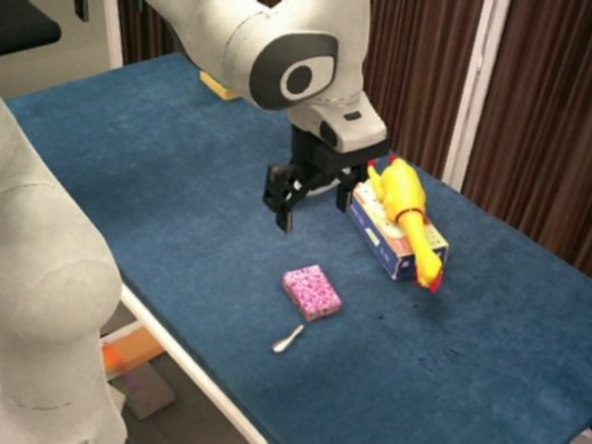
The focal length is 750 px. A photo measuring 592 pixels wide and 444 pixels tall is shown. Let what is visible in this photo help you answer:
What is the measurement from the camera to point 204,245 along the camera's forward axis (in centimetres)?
123.3

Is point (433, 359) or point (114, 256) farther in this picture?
point (114, 256)

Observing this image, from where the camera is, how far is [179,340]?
3.587 feet

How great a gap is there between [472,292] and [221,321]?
1.318 ft

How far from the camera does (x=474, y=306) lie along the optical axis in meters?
1.168

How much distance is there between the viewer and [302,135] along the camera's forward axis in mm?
897

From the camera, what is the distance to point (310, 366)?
105.1cm

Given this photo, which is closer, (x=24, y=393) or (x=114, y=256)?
(x=24, y=393)

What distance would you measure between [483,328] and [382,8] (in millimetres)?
789

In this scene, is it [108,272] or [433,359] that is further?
[433,359]

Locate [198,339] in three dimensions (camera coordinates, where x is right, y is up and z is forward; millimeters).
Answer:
(-139, -167, 1076)

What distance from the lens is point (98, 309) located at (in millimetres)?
643

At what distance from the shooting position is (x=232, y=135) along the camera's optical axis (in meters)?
1.494

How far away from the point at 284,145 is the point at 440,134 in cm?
35.7

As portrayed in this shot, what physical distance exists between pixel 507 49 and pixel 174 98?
2.230 ft

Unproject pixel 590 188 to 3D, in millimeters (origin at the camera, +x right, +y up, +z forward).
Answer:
(571, 66, 1447)

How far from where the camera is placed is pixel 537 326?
45.04 inches

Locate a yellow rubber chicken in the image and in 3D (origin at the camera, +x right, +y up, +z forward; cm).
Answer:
(398, 202), at (16.5, 3.1, 121.5)
